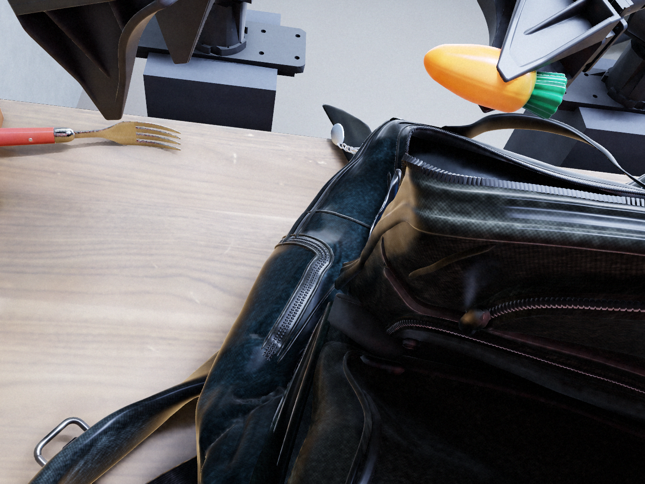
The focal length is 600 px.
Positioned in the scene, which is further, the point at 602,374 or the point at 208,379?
the point at 208,379

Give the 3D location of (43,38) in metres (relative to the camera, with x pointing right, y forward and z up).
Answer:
(-0.150, 0.321, 0.109)

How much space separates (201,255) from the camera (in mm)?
505

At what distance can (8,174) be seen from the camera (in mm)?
522

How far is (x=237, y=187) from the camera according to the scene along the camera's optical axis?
55.4cm

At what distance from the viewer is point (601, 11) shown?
37.4 centimetres

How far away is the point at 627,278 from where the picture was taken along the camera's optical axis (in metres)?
0.168

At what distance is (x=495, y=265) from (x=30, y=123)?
516mm

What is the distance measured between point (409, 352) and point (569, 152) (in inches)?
19.47

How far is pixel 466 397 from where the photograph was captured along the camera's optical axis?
0.312m

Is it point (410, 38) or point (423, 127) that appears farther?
point (410, 38)

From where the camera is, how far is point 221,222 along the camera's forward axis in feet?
1.734

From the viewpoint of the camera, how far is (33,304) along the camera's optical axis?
0.456m

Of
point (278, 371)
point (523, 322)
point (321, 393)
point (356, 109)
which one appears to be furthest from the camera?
point (356, 109)

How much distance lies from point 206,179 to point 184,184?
21 millimetres

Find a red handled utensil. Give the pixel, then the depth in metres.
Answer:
(40, 135), 0.524 metres

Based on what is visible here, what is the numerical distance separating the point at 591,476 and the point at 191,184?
39.7cm

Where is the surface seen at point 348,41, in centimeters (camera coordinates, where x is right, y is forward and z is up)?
(9.4, 215.2, 72.5)

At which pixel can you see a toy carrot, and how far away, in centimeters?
[467, 76], 37.5 centimeters
